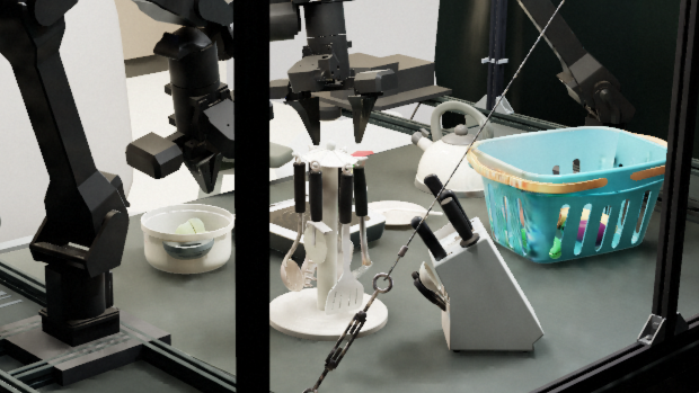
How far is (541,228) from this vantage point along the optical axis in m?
1.826

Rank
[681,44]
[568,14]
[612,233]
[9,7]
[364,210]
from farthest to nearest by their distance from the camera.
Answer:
[568,14]
[612,233]
[364,210]
[681,44]
[9,7]

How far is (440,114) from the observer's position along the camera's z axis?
7.055ft

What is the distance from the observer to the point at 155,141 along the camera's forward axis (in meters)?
1.662

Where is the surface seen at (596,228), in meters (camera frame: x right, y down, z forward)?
(0.314, 0.040, 1.858)

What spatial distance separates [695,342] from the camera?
163.8 centimetres

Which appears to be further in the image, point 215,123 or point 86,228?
point 215,123

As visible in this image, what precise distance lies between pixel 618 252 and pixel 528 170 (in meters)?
0.165

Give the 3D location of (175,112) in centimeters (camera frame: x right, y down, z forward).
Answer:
(-20.1, -9.7, 168.0)

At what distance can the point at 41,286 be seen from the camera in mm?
1717

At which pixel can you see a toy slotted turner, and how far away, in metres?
(350, 288), 1.640 metres

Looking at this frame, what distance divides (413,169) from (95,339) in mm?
791

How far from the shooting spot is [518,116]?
2.468 meters

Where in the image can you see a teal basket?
[505,177]

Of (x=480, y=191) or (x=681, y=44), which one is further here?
(x=480, y=191)

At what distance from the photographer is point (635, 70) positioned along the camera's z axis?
2340 mm

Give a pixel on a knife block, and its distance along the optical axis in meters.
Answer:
(503, 305), 1.576 meters

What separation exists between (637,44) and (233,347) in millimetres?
1017

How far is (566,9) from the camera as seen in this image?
7.783 ft

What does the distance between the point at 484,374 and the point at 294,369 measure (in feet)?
0.657

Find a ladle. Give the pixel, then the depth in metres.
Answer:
(292, 280), 1.674 metres
